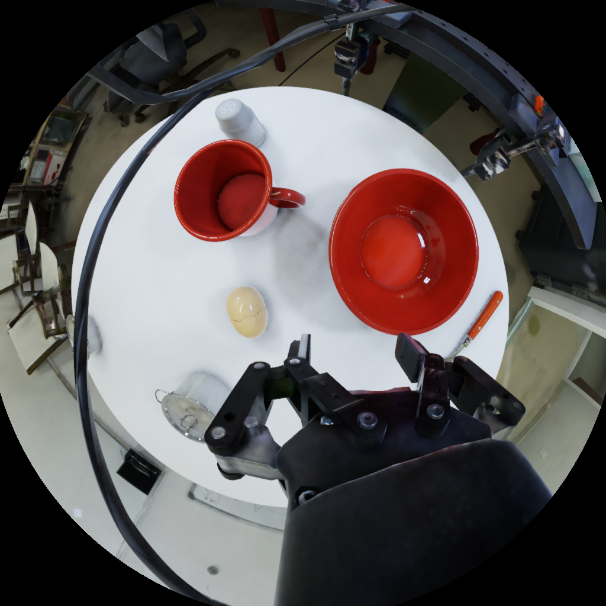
1. Using depth, how far is the grey shaker at (245,121) from the brown egg at (244,298)?
a) 7.3 in
b) 4.3 in
c) 2.6 in
d) 12.3 in
a) 7.3 in
2. Less than 3.6 in between the lens and the red cup at (239,173)?
a) No
b) Yes
a) No
3. Out of the red bowl at (418,286) and the grey shaker at (245,121), which one is the farther away?
a) the grey shaker
b) the red bowl
b) the red bowl
4. When you look at this picture and think about how far things are from the camera, which would you say is nearer, the flat steel lid at (196,415) or pixel (412,403)?
a) pixel (412,403)
b) the flat steel lid at (196,415)
a) pixel (412,403)
5. Pixel (386,357) or the brown egg at (244,298), farther from camera?
a) pixel (386,357)
b) the brown egg at (244,298)
a) pixel (386,357)
6. What is the depth value of pixel (213,113)?
a) 4.8 in
b) 7.7 in
c) 3.0 in
d) 12.2 in
b) 7.7 in
7. How far from the camera would you say pixel (127,266) is?
a) 22.3 in
b) 10.3 in
c) 4.7 in
b) 10.3 in
